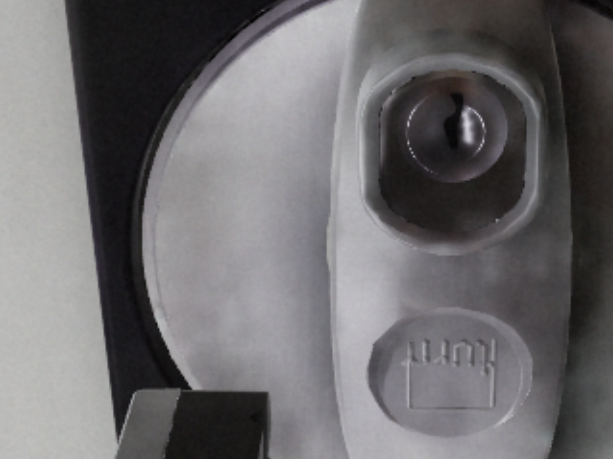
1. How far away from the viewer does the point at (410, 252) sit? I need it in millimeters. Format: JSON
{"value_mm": 162}
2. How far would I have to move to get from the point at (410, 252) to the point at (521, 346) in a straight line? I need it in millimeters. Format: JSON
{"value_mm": 18}
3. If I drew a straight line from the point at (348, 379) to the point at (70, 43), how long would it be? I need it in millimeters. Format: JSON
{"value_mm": 52}
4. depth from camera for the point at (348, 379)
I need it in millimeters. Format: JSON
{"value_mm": 171}
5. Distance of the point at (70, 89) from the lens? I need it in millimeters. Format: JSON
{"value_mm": 176}
